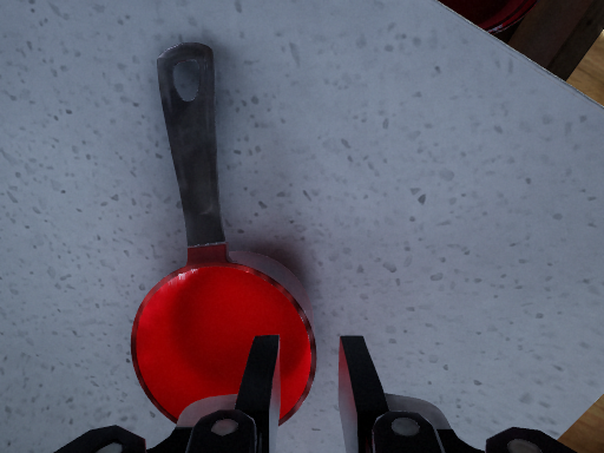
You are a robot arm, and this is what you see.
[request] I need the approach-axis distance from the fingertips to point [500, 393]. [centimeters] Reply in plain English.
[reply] The axial distance from the jaws to point [500, 393] is 5.2 cm.
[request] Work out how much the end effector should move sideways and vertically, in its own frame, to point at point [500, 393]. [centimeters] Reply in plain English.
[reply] In the gripper's own frame, pointing the fingers straight at point [500, 393] calls for a shift of 8.3 cm right and 4.2 cm down.
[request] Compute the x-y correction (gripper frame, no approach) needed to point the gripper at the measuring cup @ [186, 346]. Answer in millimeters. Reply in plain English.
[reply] The sideways and vertical offset from the gripper's axis to the measuring cup @ [186, 346] is 49 mm left and 19 mm down.
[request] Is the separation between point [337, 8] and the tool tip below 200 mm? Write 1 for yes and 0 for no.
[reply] 1
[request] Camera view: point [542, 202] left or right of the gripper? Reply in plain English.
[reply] In this image, point [542, 202] sits on the gripper's right.
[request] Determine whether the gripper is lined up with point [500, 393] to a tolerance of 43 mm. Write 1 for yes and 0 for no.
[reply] 0
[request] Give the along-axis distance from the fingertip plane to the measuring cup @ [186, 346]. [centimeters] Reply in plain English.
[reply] Measured along the approach axis, the fingertips are short of the measuring cup @ [186, 346] by 4.9 cm.
